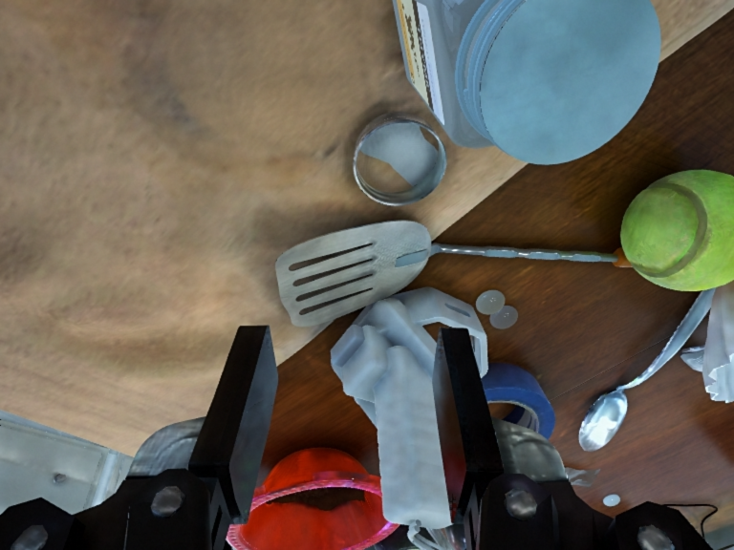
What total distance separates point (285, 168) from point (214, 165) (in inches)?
1.26

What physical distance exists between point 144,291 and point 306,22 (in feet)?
0.510

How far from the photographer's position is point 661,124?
0.763ft

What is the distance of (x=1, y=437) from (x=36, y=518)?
1569 millimetres

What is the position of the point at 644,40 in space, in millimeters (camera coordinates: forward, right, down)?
(91, 56, -48)

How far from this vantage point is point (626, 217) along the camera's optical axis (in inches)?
9.63

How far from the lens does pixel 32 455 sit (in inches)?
49.64

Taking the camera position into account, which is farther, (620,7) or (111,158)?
(111,158)

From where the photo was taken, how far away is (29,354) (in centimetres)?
26.0

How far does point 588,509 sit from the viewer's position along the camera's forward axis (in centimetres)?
7.5

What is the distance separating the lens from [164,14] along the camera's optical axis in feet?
0.557

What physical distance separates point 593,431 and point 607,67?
0.382m

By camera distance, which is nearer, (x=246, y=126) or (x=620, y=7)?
(x=620, y=7)

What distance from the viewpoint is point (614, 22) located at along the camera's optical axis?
88mm

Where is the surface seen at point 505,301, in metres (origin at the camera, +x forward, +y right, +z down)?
(0.299, 0.092, 0.018)

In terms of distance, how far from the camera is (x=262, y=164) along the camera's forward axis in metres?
0.209

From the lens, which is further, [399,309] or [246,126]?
[399,309]
